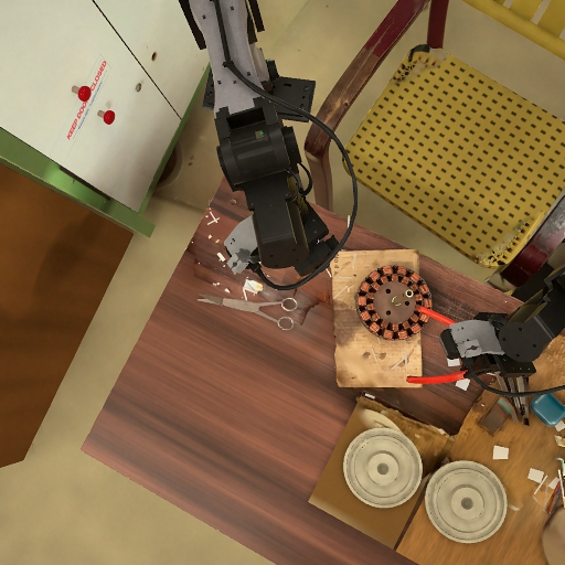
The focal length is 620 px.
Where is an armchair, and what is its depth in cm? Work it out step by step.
Location: (490, 152)
Edges: (404, 214), (506, 88)
Span in the image = sqrt((506 - 404)^2 + (214 - 88)^2) = 162 px
True span: about 37.3 cm
Distance from the camera = focal length * true span / span in the image = 620 * 37.3 / 162 = 142.8 cm
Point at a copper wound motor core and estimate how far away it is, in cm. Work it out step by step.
Location: (375, 316)
Edges: (366, 275), (420, 329)
Span in the image = sqrt((420 - 366)^2 + (329 - 275)^2) = 76 px
True span: about 13.2 cm
Distance from the camera = focal length * true span / span in the image = 620 * 13.2 / 76 = 107.7 cm
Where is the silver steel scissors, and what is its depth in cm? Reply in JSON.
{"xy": [235, 305], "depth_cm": 115.2}
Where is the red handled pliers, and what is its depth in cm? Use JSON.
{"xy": [426, 381], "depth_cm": 98.7}
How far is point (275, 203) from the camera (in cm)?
68.9
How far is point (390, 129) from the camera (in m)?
1.454
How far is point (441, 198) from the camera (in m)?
1.423
